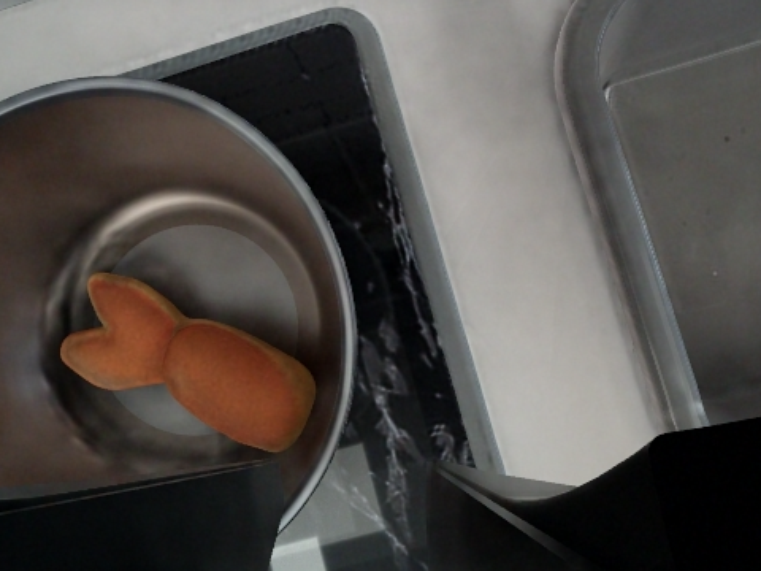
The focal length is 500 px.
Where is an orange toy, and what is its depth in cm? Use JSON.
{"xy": [118, 356], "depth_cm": 14.5}
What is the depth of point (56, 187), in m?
0.145
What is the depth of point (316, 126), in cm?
16.1
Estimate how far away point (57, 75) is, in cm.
17.2
